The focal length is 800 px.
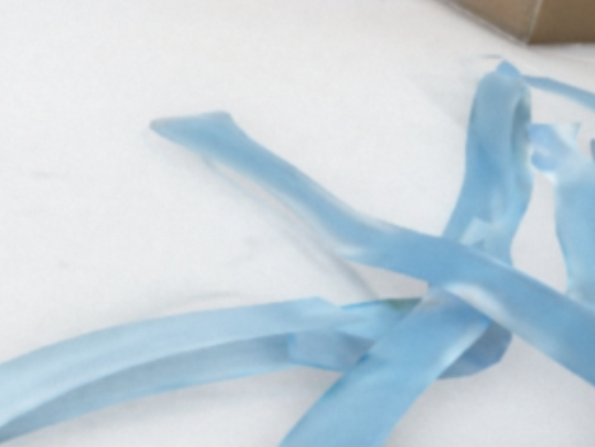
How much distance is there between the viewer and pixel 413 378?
0.386ft

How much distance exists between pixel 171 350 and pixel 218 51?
16.9 centimetres

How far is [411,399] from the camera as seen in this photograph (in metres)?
0.114

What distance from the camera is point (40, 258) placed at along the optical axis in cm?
15.0

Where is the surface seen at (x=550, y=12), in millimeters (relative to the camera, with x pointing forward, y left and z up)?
(295, -87, 73)

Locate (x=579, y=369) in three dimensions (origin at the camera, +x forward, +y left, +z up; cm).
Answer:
(11.5, -3.8, -2.0)

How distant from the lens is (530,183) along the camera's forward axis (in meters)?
0.203

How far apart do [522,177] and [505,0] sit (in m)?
0.125

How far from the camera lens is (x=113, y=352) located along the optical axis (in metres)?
0.110

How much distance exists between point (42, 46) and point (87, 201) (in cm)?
9.9

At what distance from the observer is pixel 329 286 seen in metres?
0.156

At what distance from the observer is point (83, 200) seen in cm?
17.1

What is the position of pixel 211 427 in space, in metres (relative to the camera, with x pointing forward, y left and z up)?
(0.120, 0.013, -0.031)

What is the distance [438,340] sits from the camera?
12.7cm

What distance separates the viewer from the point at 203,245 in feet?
0.532

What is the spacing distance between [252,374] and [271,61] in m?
0.155

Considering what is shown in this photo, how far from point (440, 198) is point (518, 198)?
0.73 inches

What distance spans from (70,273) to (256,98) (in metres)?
0.100
